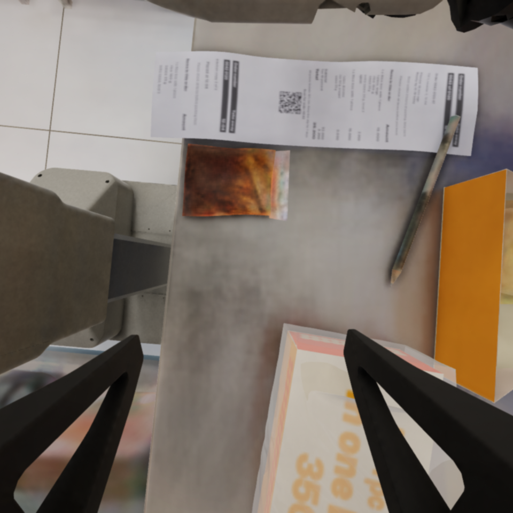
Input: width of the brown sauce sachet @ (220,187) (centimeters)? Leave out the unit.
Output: 6.1
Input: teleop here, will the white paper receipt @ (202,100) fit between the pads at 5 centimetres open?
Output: no
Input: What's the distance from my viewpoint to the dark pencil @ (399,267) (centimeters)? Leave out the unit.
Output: 24.0
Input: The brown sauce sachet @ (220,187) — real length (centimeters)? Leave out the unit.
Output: 9.5
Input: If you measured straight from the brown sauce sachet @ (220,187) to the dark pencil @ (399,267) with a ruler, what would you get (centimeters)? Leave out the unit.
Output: 17.6
